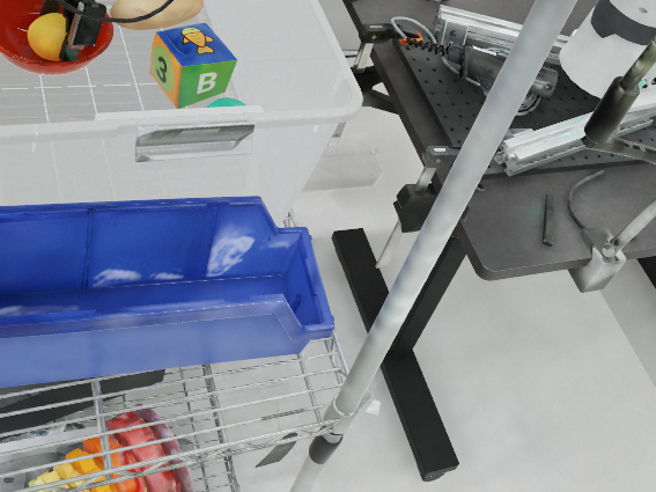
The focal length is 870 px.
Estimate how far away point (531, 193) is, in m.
1.246
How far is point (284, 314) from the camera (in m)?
0.890
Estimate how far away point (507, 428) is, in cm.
184.7
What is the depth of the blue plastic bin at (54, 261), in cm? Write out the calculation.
Real size: about 17.8 cm
Edges: (141, 200), (149, 370)
Apparent size = sqrt((149 - 141)^2 + (370 - 200)^2) = 170 px
Distance = focal length * real size / apparent size = 870 * 17.8 / 170 = 91.1 cm
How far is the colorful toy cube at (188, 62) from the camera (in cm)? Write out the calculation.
Real size: about 11.5 cm
Edges: (152, 76), (228, 48)
Apparent size = sqrt((228 - 152)^2 + (76 - 48)^2) = 81 px
Distance = focal length * real size / apparent size = 870 * 11.5 / 81 = 123.5 cm
